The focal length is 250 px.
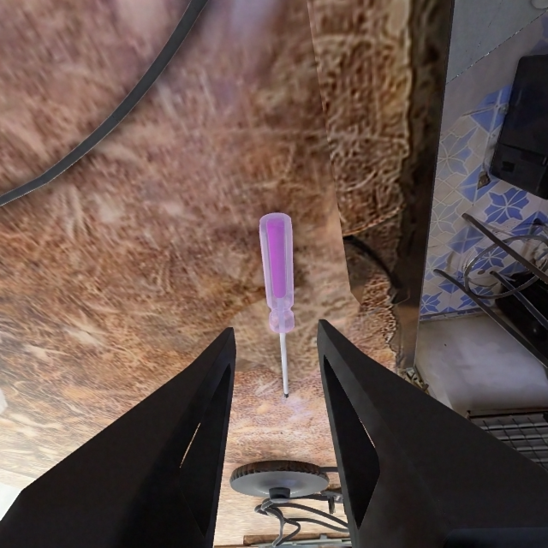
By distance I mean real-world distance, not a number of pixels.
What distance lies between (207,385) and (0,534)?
4.2 centimetres

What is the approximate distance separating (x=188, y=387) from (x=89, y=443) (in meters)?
0.022

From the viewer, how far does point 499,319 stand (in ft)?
3.525

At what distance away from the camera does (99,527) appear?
35 mm

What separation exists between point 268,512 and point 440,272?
1372 mm

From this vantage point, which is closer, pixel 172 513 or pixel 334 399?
pixel 172 513

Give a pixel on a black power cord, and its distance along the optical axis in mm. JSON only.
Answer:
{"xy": [336, 494], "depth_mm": 438}

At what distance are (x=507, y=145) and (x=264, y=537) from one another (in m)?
1.615

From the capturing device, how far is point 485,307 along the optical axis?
113.5cm

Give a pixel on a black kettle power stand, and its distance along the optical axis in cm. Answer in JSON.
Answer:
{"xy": [279, 476], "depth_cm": 36.9}

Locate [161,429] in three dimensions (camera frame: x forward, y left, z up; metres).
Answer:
(0.051, 0.023, -0.031)

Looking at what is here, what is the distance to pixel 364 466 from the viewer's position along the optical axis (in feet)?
0.259

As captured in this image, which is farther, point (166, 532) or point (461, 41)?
point (461, 41)

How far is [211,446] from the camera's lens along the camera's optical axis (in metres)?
0.085

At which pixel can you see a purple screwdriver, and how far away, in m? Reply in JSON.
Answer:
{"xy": [271, 237], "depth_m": 0.122}

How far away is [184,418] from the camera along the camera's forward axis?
56 millimetres

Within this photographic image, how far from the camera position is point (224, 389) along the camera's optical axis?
0.097m

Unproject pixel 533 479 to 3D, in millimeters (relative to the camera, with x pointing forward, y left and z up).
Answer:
(36, -37, -29)

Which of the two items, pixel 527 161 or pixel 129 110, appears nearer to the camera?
pixel 129 110

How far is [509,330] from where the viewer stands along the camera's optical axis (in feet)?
3.379
